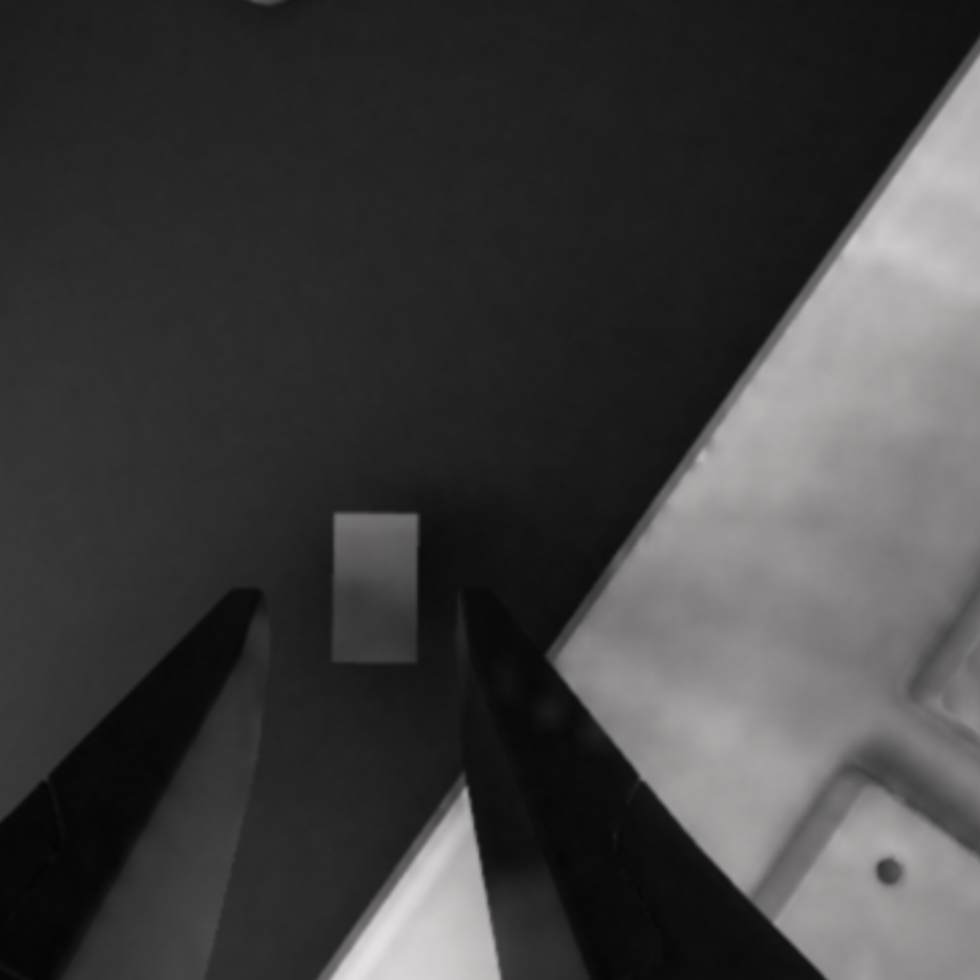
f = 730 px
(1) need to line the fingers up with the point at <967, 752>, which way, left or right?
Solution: right
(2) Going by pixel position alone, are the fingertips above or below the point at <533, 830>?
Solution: above
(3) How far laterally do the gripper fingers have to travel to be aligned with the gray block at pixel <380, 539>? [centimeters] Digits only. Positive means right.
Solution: +0.2
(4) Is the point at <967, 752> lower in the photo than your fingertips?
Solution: yes
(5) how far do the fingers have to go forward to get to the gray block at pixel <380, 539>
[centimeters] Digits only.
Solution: 1.1
